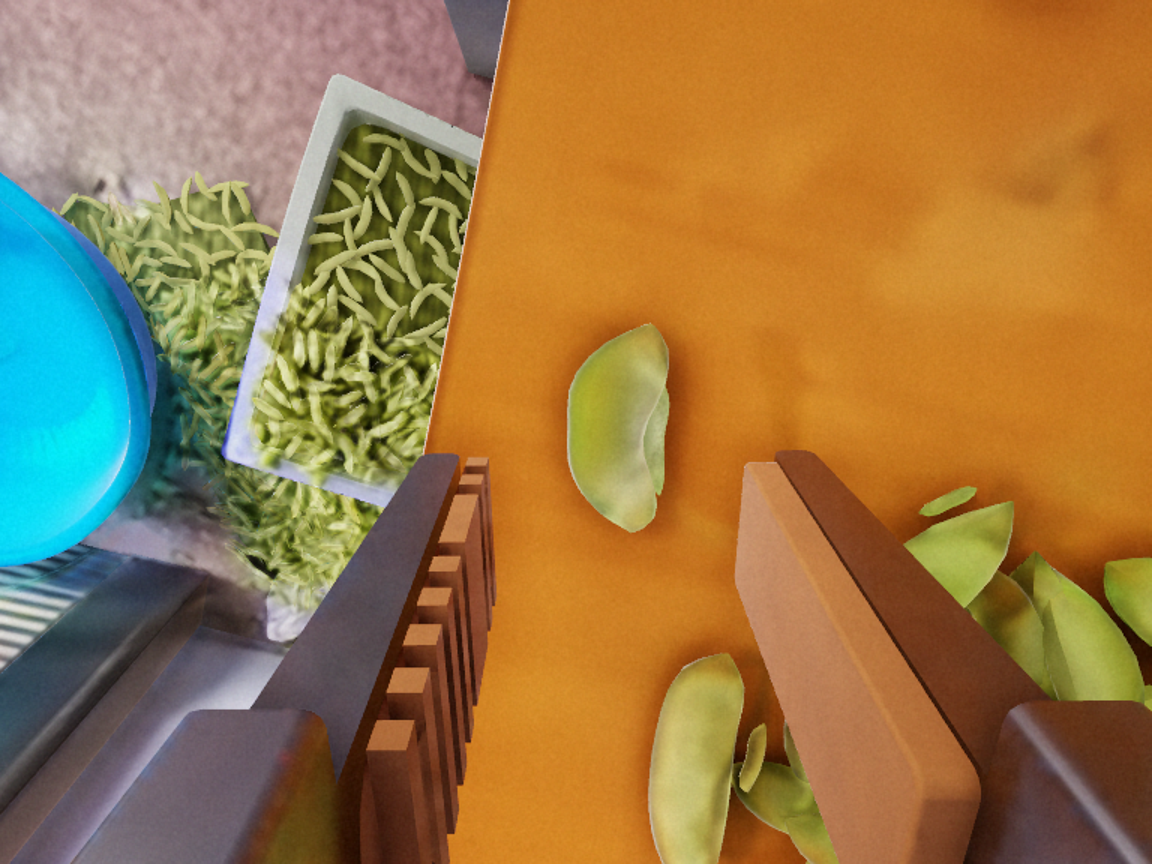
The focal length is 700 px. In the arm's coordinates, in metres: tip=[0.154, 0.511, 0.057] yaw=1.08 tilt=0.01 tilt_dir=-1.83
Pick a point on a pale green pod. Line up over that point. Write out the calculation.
Pale green pod: pixel (681, 785)
Spot straight below the gripper: (611, 468)
Error right in the image ≈ 0.010 m
Error up in the image ≈ -0.051 m
Image right, in the arm's axes = (cos(yaw), sin(yaw)) = (cos(1.08), sin(1.08)) = (0.471, 0.882)
Image up, in the arm's axes = (-sin(yaw), cos(yaw)) = (-0.882, 0.471)
Move = error right × image right + error up × image up = 0.010 × (0.471, 0.882) + (-0.051) × (-0.882, 0.471) = (0.050, -0.015) m
Goal = tip + move = (0.154, 0.511) + (0.050, -0.015) = (0.204, 0.496) m
Length of the move = √(0.050² + (-0.015)²) = 0.052 m
Already lined up (within 0.02 m)? 0.052 ≥ 0.02, so no
